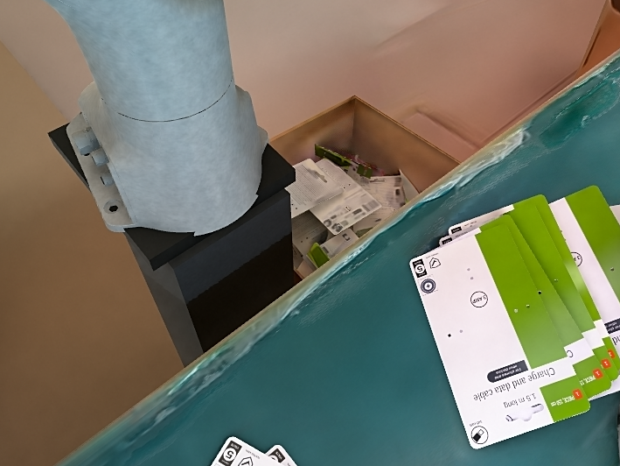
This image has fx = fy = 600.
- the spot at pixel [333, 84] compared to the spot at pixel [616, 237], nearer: the spot at pixel [616, 237]
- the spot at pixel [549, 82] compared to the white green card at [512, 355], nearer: the white green card at [512, 355]
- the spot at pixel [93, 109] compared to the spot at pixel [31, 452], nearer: the spot at pixel [93, 109]
